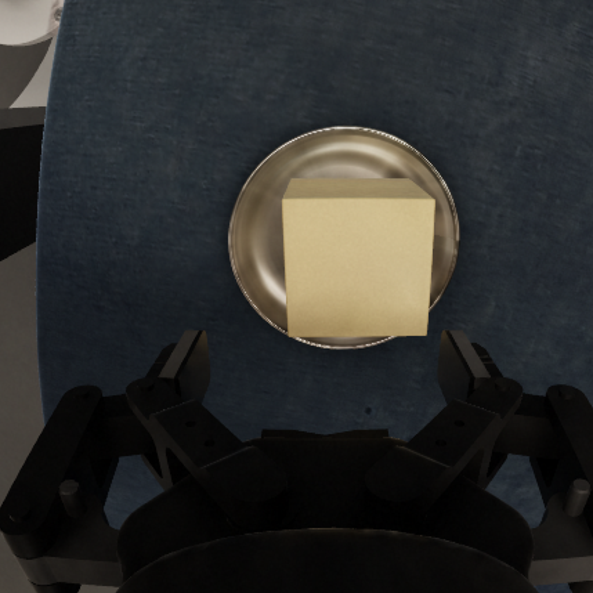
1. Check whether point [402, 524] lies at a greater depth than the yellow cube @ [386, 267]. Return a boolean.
false
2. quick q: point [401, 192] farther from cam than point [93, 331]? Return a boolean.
false
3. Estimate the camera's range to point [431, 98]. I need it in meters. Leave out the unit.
0.260
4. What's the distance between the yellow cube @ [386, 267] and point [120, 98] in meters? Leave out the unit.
0.188
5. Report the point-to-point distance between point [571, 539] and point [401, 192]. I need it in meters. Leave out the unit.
0.178
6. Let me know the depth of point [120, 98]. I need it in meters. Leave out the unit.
0.266
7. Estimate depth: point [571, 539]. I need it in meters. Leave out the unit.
0.081
